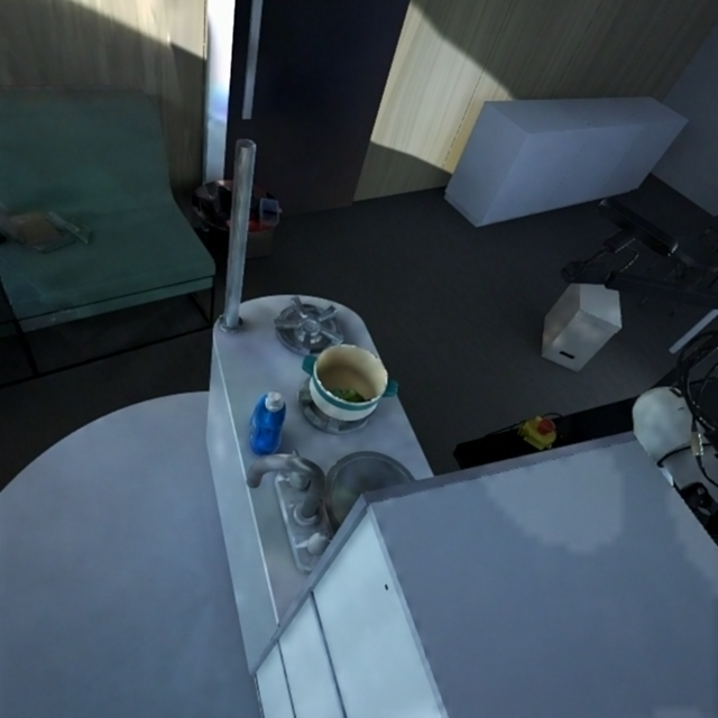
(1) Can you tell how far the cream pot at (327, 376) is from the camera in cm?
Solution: I'd say 86.2 cm.
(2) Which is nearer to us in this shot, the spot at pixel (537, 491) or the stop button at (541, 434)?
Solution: The spot at pixel (537, 491), I think.
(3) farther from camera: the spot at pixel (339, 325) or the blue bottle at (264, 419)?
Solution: The spot at pixel (339, 325) sits farther back.
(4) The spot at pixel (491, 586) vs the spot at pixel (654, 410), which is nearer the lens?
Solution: It's the spot at pixel (491, 586).
